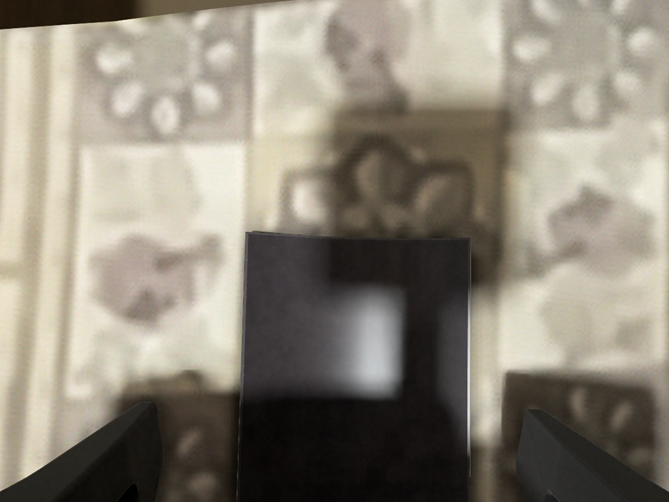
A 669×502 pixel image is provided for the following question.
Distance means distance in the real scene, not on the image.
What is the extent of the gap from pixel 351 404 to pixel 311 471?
1.7 cm

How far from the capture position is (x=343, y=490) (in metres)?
0.133

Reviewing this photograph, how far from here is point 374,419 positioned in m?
0.135

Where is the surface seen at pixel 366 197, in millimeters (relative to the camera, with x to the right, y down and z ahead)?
(7, -12, 141)

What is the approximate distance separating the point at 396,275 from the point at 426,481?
44 mm

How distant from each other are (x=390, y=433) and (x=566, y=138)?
7.7 cm

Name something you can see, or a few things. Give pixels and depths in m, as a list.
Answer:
- black curved sheet (355, 334): 0.136 m

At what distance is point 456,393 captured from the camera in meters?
0.132

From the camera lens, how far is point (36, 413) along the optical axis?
0.429ft

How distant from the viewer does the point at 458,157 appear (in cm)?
14.2

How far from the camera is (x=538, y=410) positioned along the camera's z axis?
0.111 m

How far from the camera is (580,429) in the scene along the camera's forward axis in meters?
0.138

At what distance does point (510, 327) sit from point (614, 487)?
60 millimetres

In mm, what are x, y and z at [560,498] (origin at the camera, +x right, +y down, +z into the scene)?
(35, 38, 96)

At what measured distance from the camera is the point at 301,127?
0.141m
